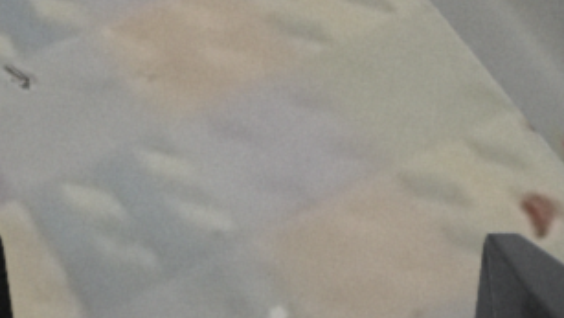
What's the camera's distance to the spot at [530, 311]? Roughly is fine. 9 cm or so.
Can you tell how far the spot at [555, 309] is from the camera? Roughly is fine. I'd say 9 cm.
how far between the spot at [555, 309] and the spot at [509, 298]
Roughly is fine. Straight line: 1 cm.
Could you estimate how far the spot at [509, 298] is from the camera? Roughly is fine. Depth: 10 cm.
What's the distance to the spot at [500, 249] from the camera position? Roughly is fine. That's 10 cm.
